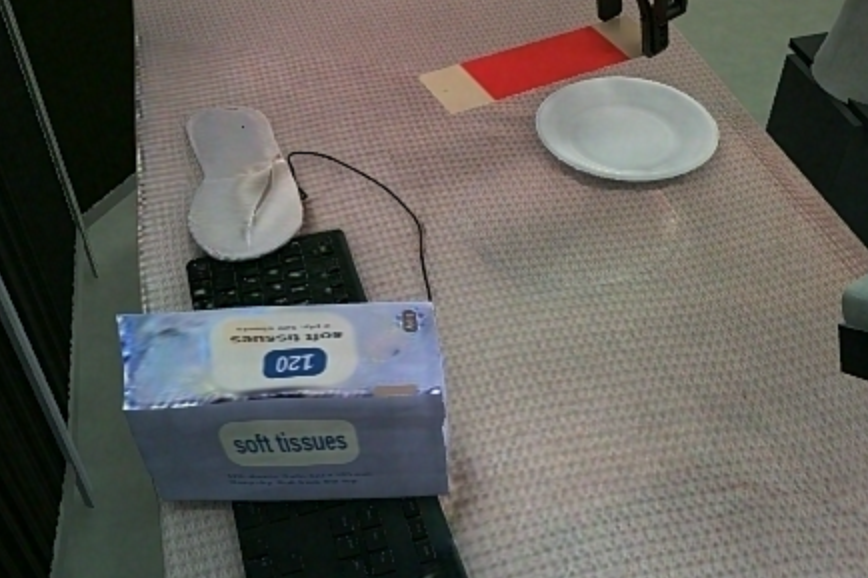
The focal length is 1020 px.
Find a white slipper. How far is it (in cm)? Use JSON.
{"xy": [245, 221], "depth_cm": 91.1}
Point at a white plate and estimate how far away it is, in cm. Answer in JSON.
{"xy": [663, 137], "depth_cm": 101.6}
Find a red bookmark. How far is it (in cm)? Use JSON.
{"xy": [539, 69], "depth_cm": 86.9}
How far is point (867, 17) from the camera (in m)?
1.00
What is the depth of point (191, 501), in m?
0.74
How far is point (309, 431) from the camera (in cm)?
66.3
